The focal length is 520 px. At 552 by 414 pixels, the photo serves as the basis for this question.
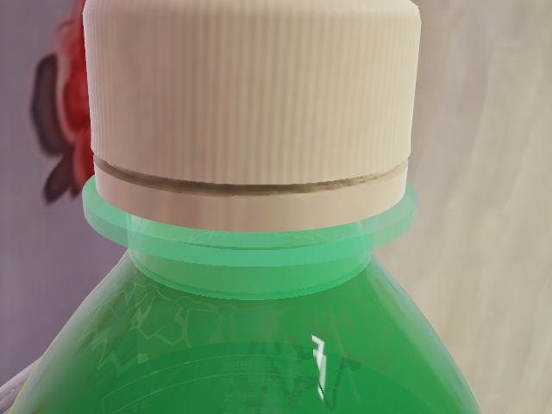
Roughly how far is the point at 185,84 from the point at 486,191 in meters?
0.092

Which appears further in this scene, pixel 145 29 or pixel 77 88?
pixel 77 88

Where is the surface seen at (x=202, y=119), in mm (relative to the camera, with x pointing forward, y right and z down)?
(37, -5, -6)

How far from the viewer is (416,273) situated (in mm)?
122

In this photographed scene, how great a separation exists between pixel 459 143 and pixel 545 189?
0.84 inches

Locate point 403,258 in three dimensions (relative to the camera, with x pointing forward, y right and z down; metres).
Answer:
(0.122, 0.030, 0.012)

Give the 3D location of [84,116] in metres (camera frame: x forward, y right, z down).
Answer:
(0.275, -0.100, -0.047)

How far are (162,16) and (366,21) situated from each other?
0.046ft

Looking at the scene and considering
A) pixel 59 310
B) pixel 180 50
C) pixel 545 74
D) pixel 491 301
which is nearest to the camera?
pixel 180 50

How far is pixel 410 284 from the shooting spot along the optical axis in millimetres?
124

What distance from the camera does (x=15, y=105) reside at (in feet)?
0.755

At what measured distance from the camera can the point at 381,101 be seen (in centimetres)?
4.0

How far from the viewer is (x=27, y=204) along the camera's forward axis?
247 mm

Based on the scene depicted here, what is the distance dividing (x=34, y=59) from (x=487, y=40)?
0.668ft

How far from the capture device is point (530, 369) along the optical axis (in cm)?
13.0

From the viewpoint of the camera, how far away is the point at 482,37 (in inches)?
3.98

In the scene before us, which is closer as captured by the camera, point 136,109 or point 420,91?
point 136,109

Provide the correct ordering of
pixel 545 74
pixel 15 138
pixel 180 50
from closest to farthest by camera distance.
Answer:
1. pixel 180 50
2. pixel 545 74
3. pixel 15 138

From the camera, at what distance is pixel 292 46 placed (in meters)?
0.035

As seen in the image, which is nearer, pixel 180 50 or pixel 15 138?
pixel 180 50

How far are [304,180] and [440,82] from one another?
0.077m

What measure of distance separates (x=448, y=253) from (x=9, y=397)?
0.233 metres

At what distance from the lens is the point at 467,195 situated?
11.3cm
